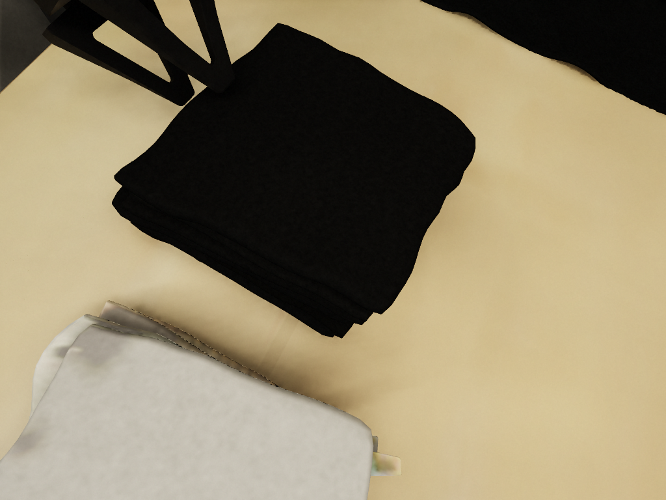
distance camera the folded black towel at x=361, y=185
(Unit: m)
Approx. 0.211 m
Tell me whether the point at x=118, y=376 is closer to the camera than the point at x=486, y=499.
Yes
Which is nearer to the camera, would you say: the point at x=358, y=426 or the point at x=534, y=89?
The point at x=358, y=426
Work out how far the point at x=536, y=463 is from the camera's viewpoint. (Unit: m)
Approx. 0.268 m
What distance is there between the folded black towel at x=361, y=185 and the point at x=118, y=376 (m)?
Approx. 0.161 m
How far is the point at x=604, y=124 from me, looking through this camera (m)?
Approx. 0.372 m
